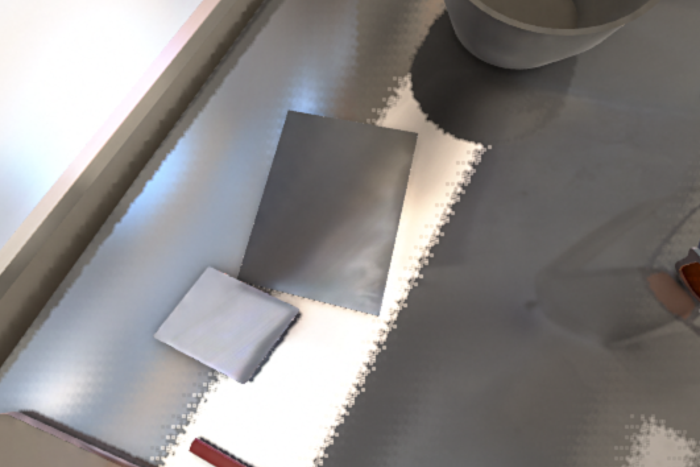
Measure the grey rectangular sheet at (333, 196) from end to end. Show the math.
Real span ≈ 21.8 cm
Endpoints: (308, 297), (352, 121)
Span in pixels = √((352 − 308)² + (297 − 121)²) = 181 px
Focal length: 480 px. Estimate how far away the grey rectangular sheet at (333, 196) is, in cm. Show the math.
Depth = focal length × real span / span in pixels = 480 × 21.8 / 181 = 57.8 cm
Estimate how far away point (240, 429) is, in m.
0.495
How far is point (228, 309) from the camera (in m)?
0.512
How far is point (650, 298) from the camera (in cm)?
49.1
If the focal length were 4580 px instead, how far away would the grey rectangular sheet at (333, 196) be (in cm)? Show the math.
Depth = focal length × real span / span in pixels = 4580 × 21.8 / 181 = 551.6 cm
